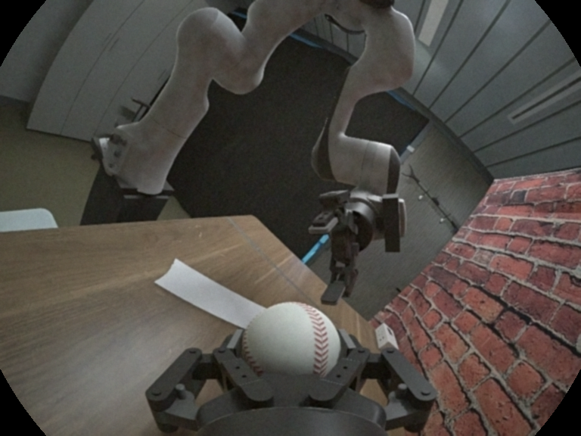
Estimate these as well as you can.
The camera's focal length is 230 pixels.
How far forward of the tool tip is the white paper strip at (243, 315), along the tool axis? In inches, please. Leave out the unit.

7.9

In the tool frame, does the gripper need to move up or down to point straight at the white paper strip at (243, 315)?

down

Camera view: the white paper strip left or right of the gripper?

left

